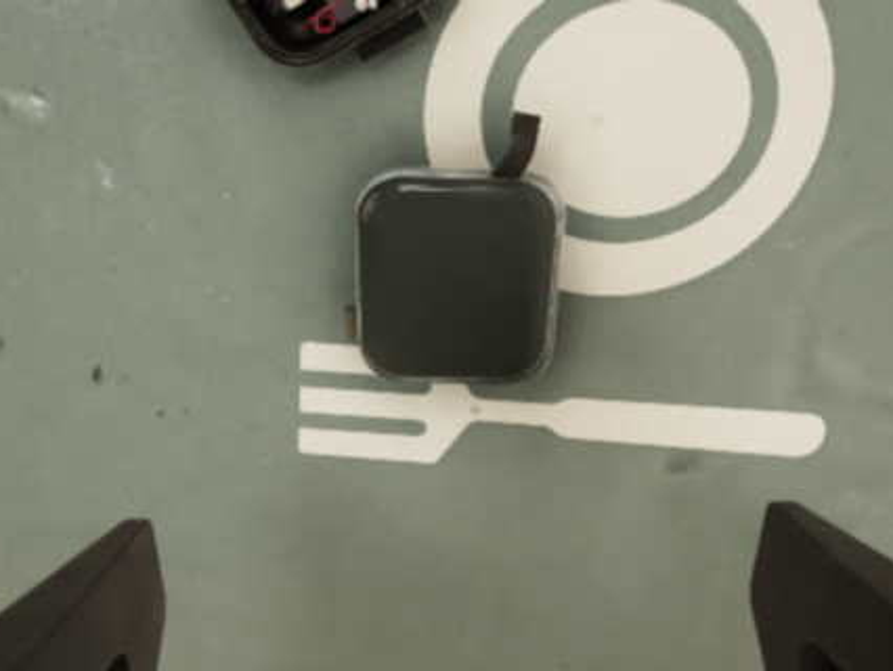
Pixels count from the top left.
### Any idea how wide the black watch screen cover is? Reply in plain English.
To grasp the black watch screen cover, the gripper must open about 3.6 cm.

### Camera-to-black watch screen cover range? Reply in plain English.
Along the camera's viewing axis, the black watch screen cover is 18.2 cm out.

